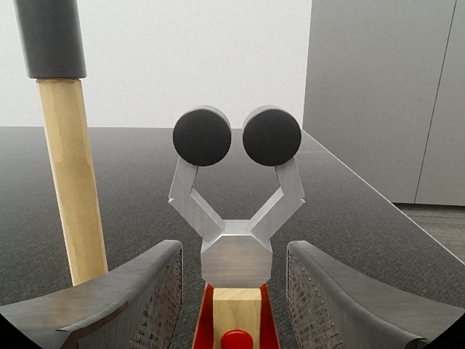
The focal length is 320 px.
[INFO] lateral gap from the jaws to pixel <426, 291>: 13.9 cm to the right.
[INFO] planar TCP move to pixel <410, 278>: 13.6 cm to the right, 7.3 cm down.
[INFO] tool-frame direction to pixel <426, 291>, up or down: Down.
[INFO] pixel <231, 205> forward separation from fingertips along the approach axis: 25.9 cm.
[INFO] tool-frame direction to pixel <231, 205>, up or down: Down.
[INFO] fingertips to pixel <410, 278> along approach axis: 12.8 cm.
